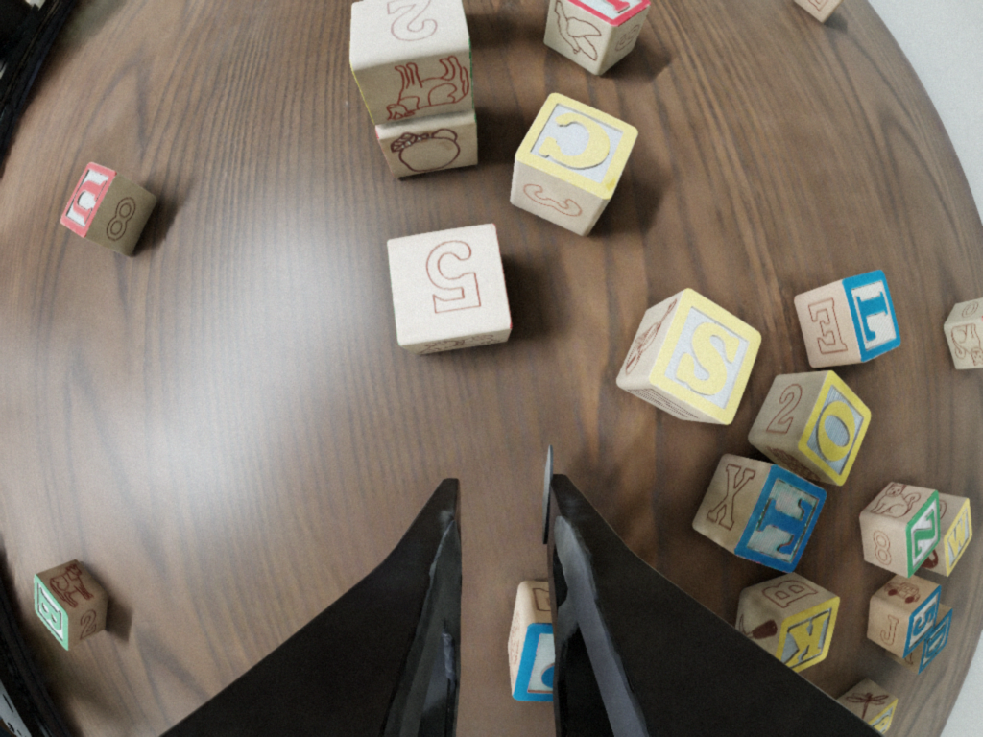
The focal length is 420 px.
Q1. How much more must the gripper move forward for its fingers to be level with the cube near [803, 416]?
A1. 2.6 cm or so.

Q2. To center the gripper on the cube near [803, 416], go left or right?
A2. Right!

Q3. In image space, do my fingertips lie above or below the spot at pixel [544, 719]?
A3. The fingertips appear above the spot at pixel [544, 719] in the photo.

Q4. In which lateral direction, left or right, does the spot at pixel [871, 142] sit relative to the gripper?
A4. Easy: right.

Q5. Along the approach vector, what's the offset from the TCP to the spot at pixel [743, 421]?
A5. Looks like 4.8 cm.

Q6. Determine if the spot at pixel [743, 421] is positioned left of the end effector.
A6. no

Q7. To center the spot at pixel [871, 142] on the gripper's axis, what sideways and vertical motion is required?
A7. The in-plane displacement from the gripper axis to the spot at pixel [871, 142] amounts to 21.2 cm to the right and 11.2 cm up.

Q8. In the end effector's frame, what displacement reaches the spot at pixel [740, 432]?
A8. In the gripper frame, the offset from the fingertips to the spot at pixel [740, 432] is 8.8 cm to the right, 1.8 cm down and 4.6 cm forward.

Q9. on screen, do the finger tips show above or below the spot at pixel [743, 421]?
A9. The finger tips appear below the spot at pixel [743, 421] in the image.

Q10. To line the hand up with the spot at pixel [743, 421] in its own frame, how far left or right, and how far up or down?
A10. The gripper should go 9.0 cm to the right and 1.5 cm down.

